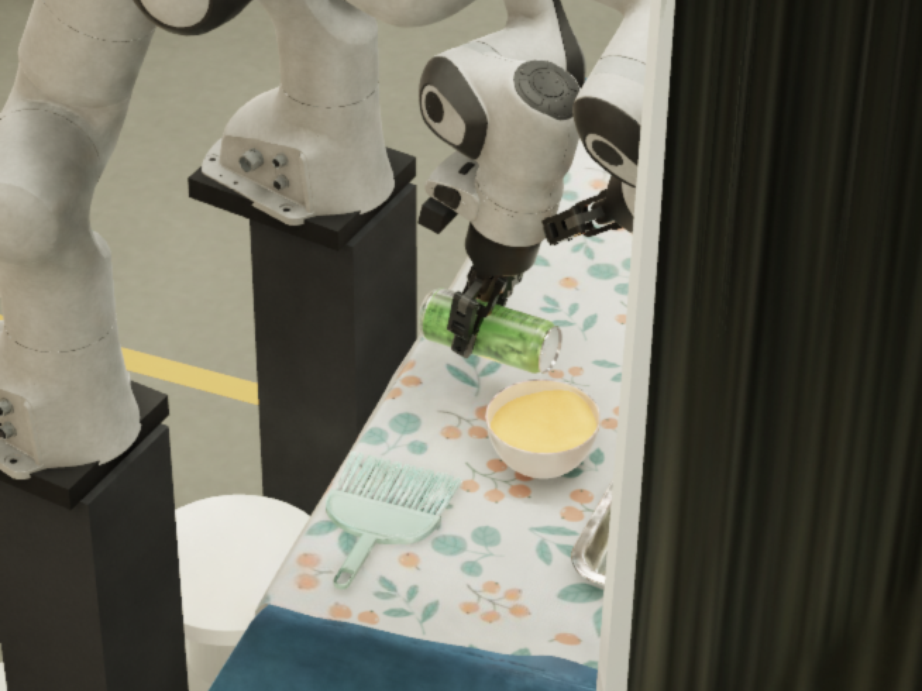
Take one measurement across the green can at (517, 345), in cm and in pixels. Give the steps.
Real span ~ 5.6 cm
Opposite edges: (511, 366), (527, 314)
Apparent span = sqrt((527 - 511)**2 + (366 - 314)**2) = 54 px
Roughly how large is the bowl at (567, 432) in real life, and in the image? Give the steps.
Real span ~ 11.3 cm
Opposite edges: (487, 428), (599, 428)
Apparent span = 599 - 487 = 112 px
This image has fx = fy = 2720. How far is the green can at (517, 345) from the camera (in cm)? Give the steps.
Depth = focal length * real span / apparent span = 2720 * 5.6 / 54 = 282.1 cm
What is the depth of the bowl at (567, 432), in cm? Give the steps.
Depth = focal length * real span / apparent span = 2720 * 11.3 / 112 = 274.4 cm
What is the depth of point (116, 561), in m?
2.810
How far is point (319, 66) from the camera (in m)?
2.967
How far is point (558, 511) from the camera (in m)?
2.728
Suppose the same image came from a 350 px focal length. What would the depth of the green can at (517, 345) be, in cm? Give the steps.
Depth = focal length * real span / apparent span = 350 * 5.6 / 54 = 36.3 cm
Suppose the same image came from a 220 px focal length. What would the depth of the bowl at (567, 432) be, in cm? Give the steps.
Depth = focal length * real span / apparent span = 220 * 11.3 / 112 = 22.2 cm
